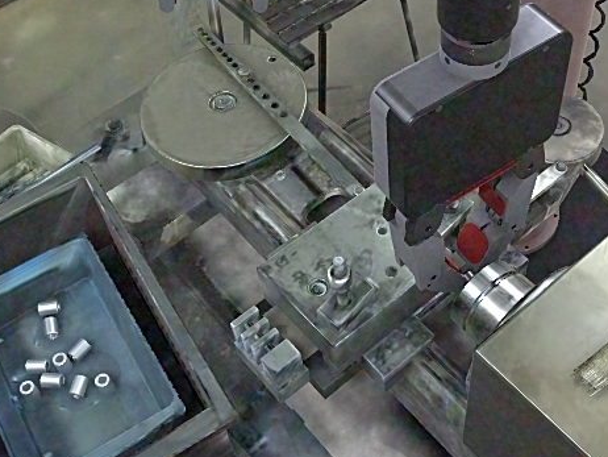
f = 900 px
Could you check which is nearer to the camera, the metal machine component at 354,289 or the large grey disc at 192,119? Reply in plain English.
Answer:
The metal machine component is closest.
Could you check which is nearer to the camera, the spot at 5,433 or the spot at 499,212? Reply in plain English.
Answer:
The spot at 499,212 is closest.
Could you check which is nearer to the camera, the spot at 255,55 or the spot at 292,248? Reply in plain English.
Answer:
The spot at 292,248 is closest.
